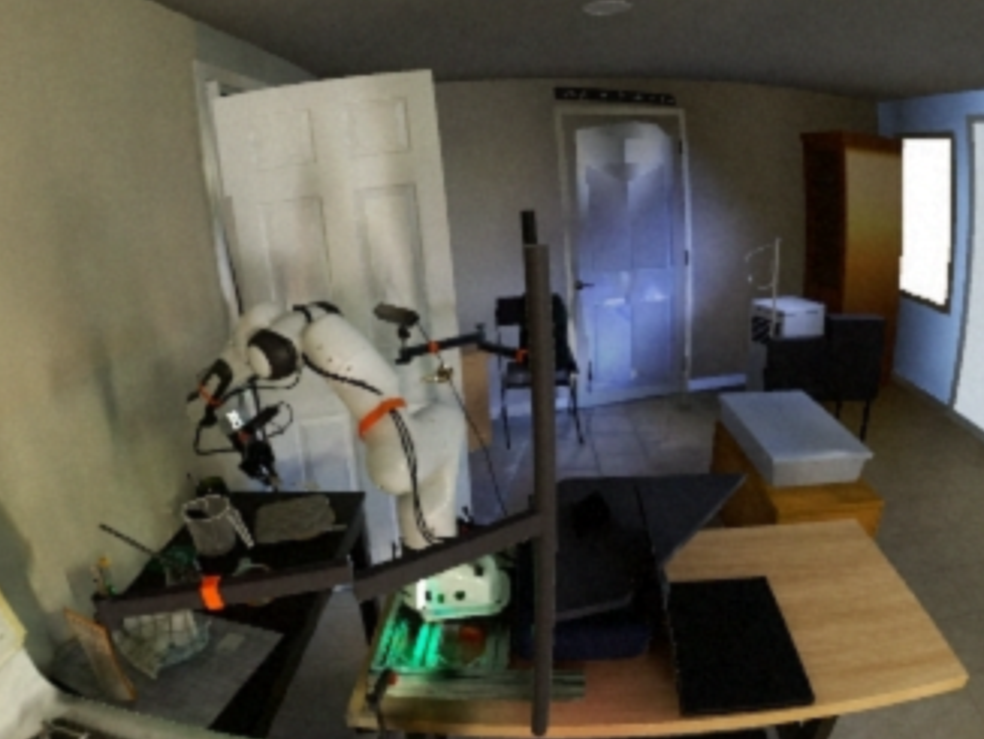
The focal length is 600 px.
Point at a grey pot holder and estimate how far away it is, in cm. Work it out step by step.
Pixel: (285, 517)
Opposite edges: (257, 525), (331, 510)
Apparent size = sqrt((331 - 257)^2 + (525 - 510)^2) = 76 px
Physical size: about 20.9 cm
Distance from the camera = focal length * physical size / apparent size = 600 * 20.9 / 76 = 165.0 cm
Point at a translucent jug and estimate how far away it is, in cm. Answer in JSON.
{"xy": [221, 520], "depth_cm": 144.7}
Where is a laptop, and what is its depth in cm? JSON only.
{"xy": [725, 637], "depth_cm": 97.8}
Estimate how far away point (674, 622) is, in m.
1.049
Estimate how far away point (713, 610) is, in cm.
105.5
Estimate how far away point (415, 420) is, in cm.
105.2
